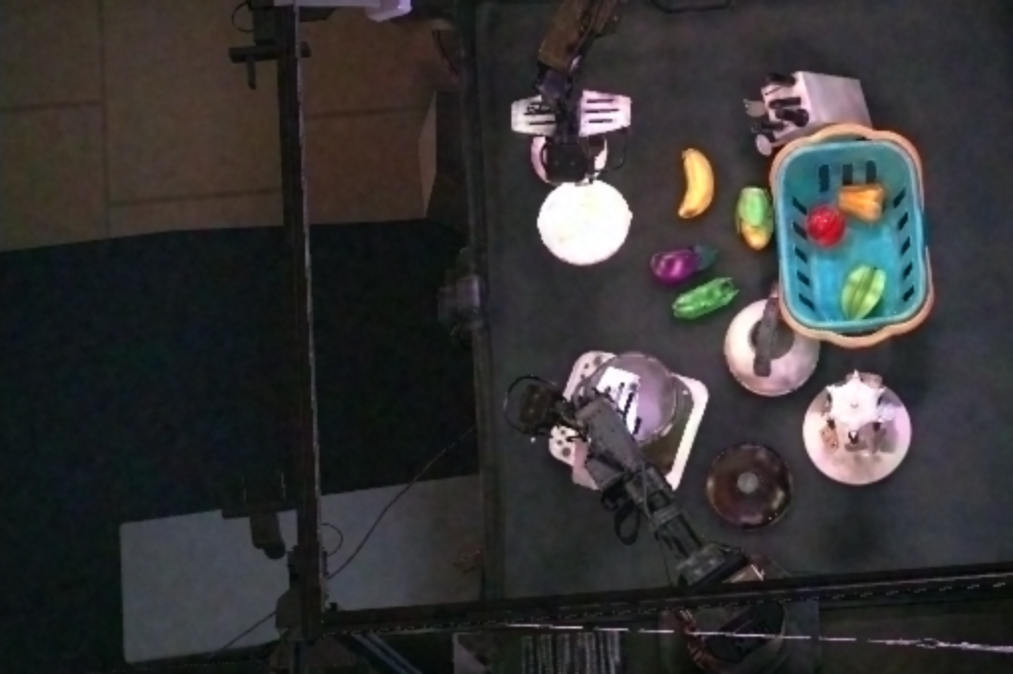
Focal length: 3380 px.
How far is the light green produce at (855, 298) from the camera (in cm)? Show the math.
Physical span ~ 7.6 cm
Edges: (844, 316), (877, 267)
Apparent span = sqrt((877 - 844)**2 + (316 - 267)**2) = 59 px
Depth = focal length * physical span / apparent span = 3380 * 7.6 / 59 = 435.4 cm
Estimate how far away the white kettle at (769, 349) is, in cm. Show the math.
Physical span ~ 12.2 cm
Edges: (743, 309), (795, 388)
Apparent span = sqrt((795 - 743)**2 + (388 - 309)**2) = 95 px
Depth = focal length * physical span / apparent span = 3380 * 12.2 / 95 = 434.1 cm
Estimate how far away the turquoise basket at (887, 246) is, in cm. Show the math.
Physical span ~ 28.8 cm
Edges: (842, 124), (860, 346)
Apparent span = sqrt((860 - 842)**2 + (346 - 124)**2) = 223 px
Depth = focal length * physical span / apparent span = 3380 * 28.8 / 223 = 436.5 cm
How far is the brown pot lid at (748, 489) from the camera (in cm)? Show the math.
Physical span ~ 11.4 cm
Edges: (748, 442), (748, 530)
Apparent span = 530 - 442 = 88 px
Depth = focal length * physical span / apparent span = 3380 * 11.4 / 88 = 437.9 cm
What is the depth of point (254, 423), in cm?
519.5
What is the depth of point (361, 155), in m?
5.269
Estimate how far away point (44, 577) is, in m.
5.186
